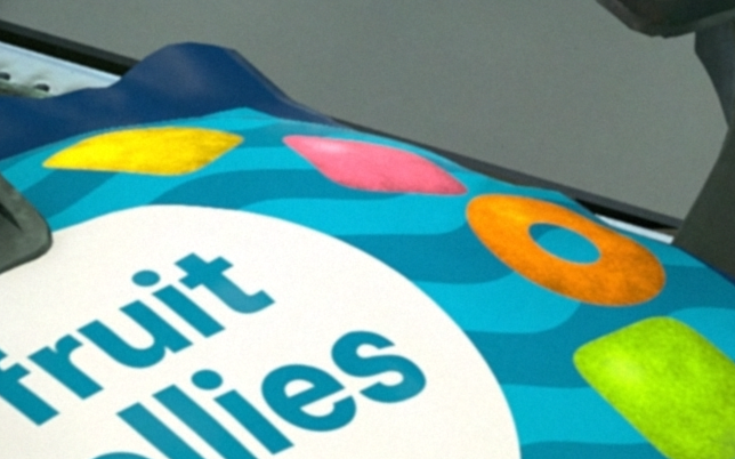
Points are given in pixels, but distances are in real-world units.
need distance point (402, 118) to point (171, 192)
46.7 cm or so.
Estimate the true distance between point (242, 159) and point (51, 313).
That's roughly 4.5 cm.
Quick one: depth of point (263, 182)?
The depth is 41.5 cm.
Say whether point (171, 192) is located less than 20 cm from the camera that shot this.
no
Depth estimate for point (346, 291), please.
I'd say 39.5 cm.
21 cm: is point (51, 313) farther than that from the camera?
yes
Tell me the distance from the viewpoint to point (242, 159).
42.2 cm.
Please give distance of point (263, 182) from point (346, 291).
Best guess: 2.6 cm.
